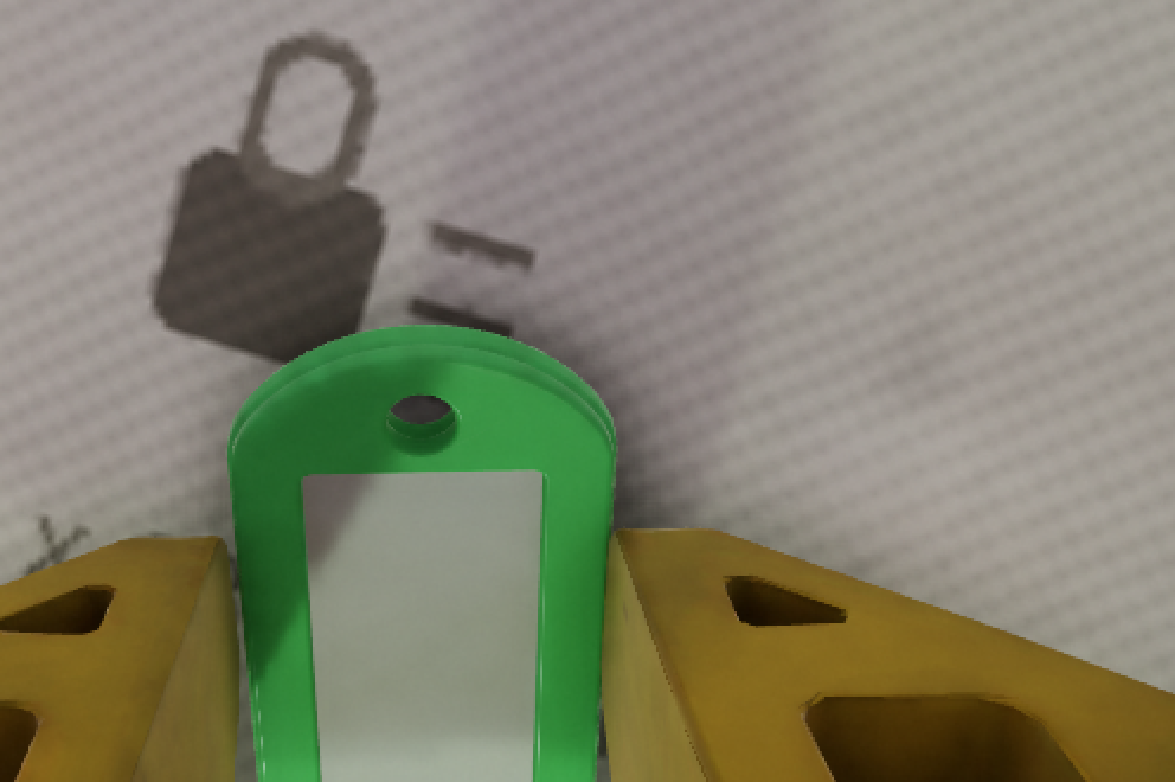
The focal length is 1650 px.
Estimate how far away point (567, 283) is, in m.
0.110
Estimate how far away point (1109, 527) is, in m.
0.109
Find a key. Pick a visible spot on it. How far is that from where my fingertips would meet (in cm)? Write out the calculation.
Where the fingertips would meet: at (423, 593), depth: about 9.8 cm
Key: at (368, 709), depth: about 10.2 cm
Forward = object depth - fingertip depth = 10.2 - 9.8 = 0.4 cm
Right of the fingertips: about -0.3 cm
Down from the fingertips: about 0.8 cm
Total distance = sqrt(forward^2 + right^2 + down^2) = sqrt(0.4^2 + (-0.3)^2 + 0.8^2) = 0.9 cm
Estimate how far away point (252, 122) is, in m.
0.111
